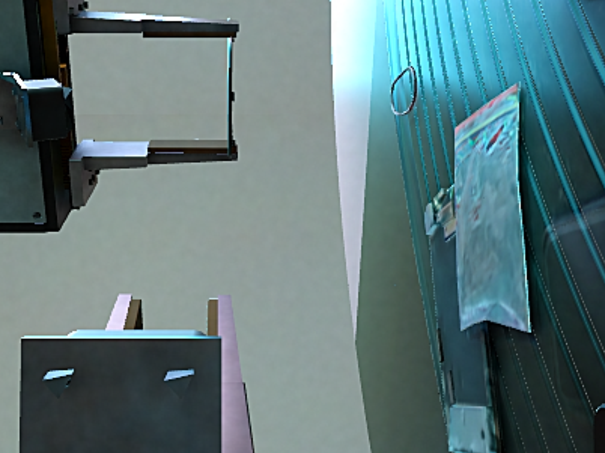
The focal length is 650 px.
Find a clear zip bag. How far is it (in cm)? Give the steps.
Position in the image: (488, 203)
Opposite edges: (485, 104), (494, 321)
Apparent size = √((494 - 485)² + (321 - 104)²) = 217 px
Actual size ≈ 10.5 cm
Distance from the camera = focal length · actual size / apparent size = 650 · 10.5 / 217 = 31.5 cm
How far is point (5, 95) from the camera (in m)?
0.316
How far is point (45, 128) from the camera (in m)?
0.294
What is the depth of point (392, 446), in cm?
51.5
